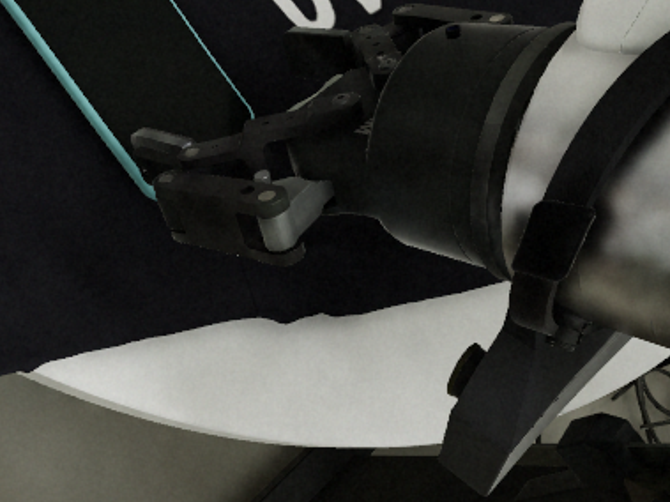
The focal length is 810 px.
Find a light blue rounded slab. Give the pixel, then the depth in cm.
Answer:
(133, 27), 37.2 cm

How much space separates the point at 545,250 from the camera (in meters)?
0.215

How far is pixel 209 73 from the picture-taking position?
0.387m

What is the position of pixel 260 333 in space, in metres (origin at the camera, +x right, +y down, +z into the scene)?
(-0.036, 0.040, 0.390)

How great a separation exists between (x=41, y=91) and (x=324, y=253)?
156 millimetres

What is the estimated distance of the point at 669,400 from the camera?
162.2 centimetres

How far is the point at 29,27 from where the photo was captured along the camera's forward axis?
34.7 cm

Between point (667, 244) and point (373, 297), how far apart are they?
0.760ft

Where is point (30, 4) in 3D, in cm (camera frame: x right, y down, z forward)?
(-13.3, -10.8, 34.9)

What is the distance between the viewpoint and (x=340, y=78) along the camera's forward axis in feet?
1.051

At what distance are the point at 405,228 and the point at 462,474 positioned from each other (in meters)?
0.090

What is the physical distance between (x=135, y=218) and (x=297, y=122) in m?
0.113

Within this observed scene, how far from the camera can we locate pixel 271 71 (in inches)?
16.55

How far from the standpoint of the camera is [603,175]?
0.204m

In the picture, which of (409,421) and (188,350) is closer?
(188,350)

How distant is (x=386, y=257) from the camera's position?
1.418ft
